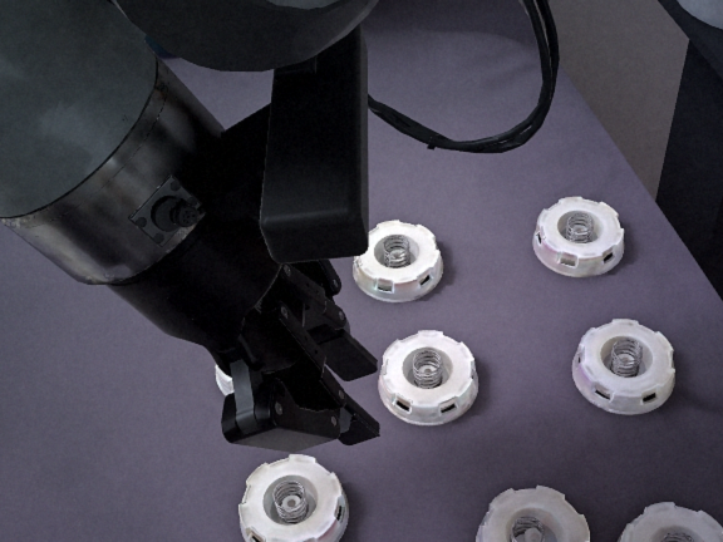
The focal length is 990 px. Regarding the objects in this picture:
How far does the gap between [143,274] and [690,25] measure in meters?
0.622

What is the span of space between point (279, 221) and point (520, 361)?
34.6 cm

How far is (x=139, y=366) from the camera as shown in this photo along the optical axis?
0.679 meters

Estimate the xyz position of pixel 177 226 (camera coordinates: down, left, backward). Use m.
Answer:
(-0.017, 0.069, -0.371)

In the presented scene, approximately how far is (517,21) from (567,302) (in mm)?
330

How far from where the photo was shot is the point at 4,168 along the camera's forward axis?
0.346m

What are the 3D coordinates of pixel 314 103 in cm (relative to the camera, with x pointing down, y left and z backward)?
(-6.5, 1.8, -38.5)

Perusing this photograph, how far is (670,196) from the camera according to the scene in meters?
1.108

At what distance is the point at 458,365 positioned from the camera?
0.637 metres

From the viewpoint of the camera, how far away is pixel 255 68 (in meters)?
0.300

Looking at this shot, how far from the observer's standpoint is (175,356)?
68.2cm

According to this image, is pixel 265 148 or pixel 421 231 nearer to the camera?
pixel 265 148

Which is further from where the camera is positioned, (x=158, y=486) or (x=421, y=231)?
(x=421, y=231)

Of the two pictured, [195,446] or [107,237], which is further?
[195,446]

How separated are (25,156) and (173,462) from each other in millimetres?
329

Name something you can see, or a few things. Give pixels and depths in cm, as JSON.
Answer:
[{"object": "grey spring", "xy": [437, 368], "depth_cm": 62.8}]

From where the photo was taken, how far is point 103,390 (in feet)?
2.193

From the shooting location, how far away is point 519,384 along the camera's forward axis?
0.645 metres
